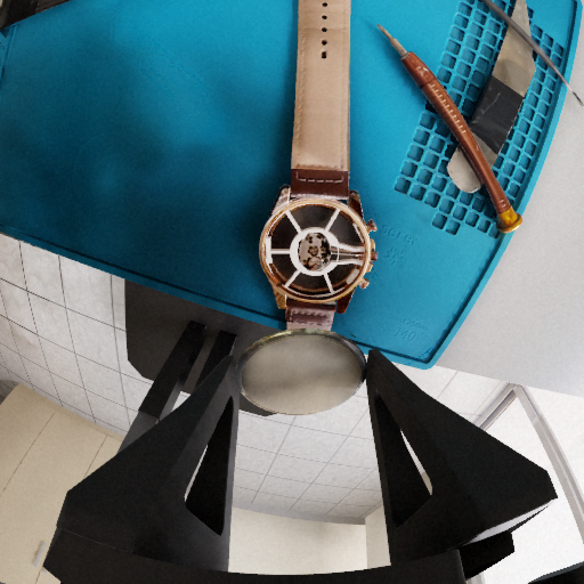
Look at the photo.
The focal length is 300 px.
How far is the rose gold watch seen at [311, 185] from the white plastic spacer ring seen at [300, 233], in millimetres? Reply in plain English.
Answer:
The distance of the rose gold watch seen at [311, 185] from the white plastic spacer ring seen at [300, 233] is about 21 mm.
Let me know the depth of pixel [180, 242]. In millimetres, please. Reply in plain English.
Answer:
Looking through the camera, pixel [180, 242] is about 143 mm away.
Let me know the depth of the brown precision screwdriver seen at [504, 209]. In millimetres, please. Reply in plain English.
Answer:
The scene depth at the brown precision screwdriver seen at [504, 209] is 111 mm.
